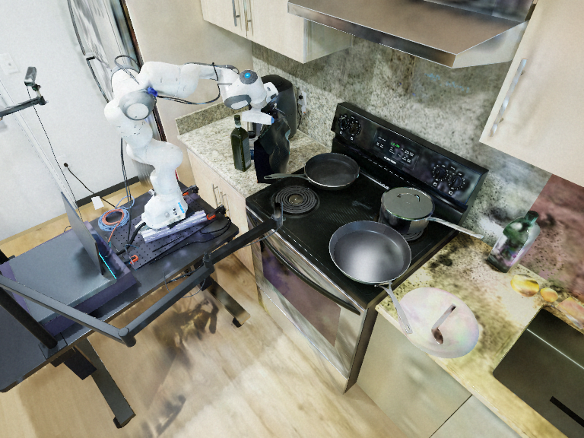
- the laptop at (70,254) z-depth: 1.50 meters
- the black frying pan at (377,252) distance from lens: 1.41 meters
- the spot at (449,34) camera distance: 0.87 meters
- camera-to-green bottle at (507,251) distance: 1.35 meters
